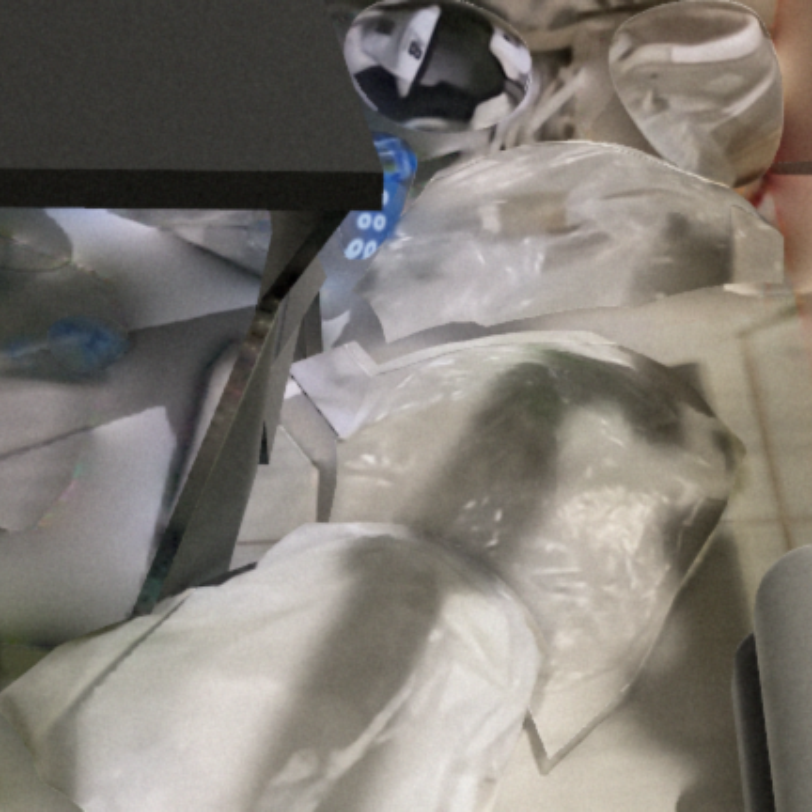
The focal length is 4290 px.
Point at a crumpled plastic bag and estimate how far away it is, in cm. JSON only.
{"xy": [624, 224], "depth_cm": 298.4}
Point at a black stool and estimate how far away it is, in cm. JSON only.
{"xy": [14, 96], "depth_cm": 256.2}
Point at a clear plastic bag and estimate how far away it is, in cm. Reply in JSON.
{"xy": [502, 431], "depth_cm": 284.6}
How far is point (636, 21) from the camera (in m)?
3.066
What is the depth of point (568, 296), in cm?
298.3
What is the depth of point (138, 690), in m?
2.701
